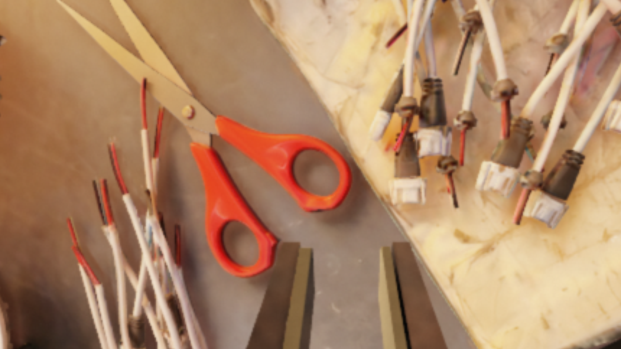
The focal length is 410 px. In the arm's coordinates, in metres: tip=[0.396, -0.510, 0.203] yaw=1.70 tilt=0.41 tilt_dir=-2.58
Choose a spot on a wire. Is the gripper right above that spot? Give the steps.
Wire: pixel (423, 16)
Going straight down, the gripper lands at: (384, 210)
Error right in the image ≈ 0.018 m
Error up in the image ≈ 0.082 m
Image right, in the arm's axes = (cos(yaw), sin(yaw)) = (cos(1.70), sin(1.70)) = (-0.129, 0.992)
Image up, in the arm's axes = (-sin(yaw), cos(yaw)) = (-0.992, -0.129)
Move = error right × image right + error up × image up = 0.018 × (-0.129, 0.992) + 0.082 × (-0.992, -0.129) = (-0.084, 0.007) m
Target = tip + move = (0.396, -0.510) + (-0.084, 0.007) = (0.312, -0.503) m
Distance to move = √((-0.084)² + 0.007²) = 0.084 m
Lined up (within 0.02 m)? 0.084 ≥ 0.02, so no
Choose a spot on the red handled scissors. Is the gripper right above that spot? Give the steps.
Red handled scissors: pixel (226, 199)
Going straight down, the gripper lands at: (384, 210)
Error right in the image ≈ -0.081 m
Error up in the image ≈ 0.004 m
Image right, in the arm's axes = (cos(yaw), sin(yaw)) = (cos(1.70), sin(1.70)) = (-0.129, 0.992)
Image up, in the arm's axes = (-sin(yaw), cos(yaw)) = (-0.992, -0.129)
Move = error right × image right + error up × image up = -0.081 × (-0.129, 0.992) + 0.004 × (-0.992, -0.129) = (0.006, -0.081) m
Target = tip + move = (0.396, -0.510) + (0.006, -0.081) = (0.402, -0.591) m
Distance to move = √(0.006² + (-0.081)²) = 0.081 m
Lined up (within 0.02 m)? 0.081 ≥ 0.02, so no
